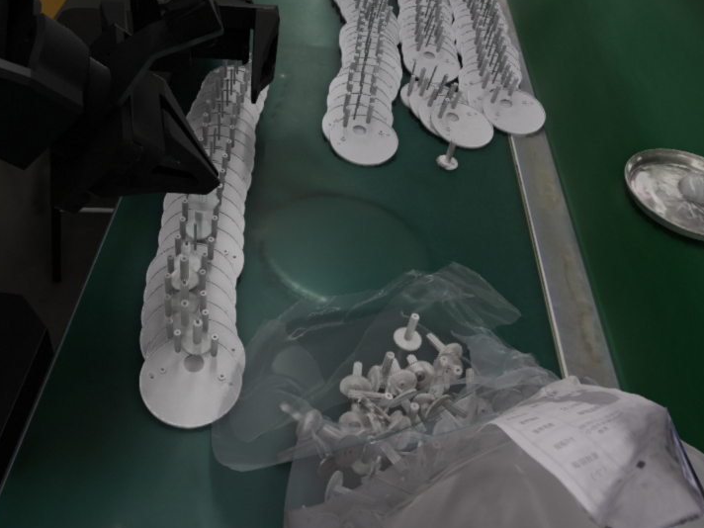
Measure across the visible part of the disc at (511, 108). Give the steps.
Physical size ≈ 5.9 cm
Edge pixels: (495, 89), (532, 133)
Size in the image = sqrt((532 - 495)^2 + (133 - 89)^2) = 57 px
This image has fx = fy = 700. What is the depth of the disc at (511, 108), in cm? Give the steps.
Depth = focal length * physical size / size in the image = 700 * 5.9 / 57 = 72.5 cm
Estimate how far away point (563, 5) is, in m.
0.959
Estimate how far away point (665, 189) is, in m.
0.679
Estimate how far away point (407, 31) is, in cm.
81.2
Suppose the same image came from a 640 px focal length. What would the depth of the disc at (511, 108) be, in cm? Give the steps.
Depth = focal length * physical size / size in the image = 640 * 5.9 / 57 = 66.2 cm
